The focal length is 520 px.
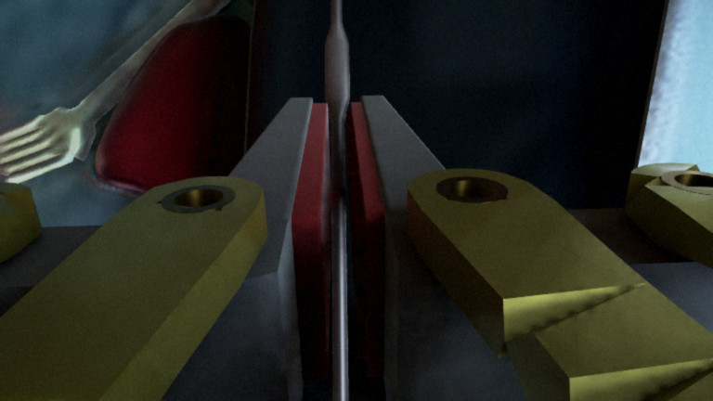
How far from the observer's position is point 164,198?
43 millimetres

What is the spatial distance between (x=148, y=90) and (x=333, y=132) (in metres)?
0.15

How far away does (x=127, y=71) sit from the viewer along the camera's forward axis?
10.19 inches

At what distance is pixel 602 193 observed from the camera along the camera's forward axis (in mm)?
151

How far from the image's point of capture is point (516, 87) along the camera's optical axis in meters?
0.16

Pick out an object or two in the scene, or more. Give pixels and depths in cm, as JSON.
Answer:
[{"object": "thin rod", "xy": [332, 58], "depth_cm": 12.1}]

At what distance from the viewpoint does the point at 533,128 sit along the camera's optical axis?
0.16m

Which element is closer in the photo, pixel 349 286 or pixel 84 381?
pixel 84 381

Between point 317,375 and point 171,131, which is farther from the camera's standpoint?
point 171,131

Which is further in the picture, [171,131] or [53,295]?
[171,131]

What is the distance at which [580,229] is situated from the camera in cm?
3.6

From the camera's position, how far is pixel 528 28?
166mm

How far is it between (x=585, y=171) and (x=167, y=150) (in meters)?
0.16

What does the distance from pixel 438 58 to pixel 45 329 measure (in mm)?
163

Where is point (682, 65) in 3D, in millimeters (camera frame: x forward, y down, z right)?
(133, -35, 84)

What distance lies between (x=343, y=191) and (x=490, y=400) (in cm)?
7.0

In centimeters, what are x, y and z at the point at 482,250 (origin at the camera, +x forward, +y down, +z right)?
(3.4, 0.3, 0.8)

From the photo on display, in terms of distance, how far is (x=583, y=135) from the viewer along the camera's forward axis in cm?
15.5
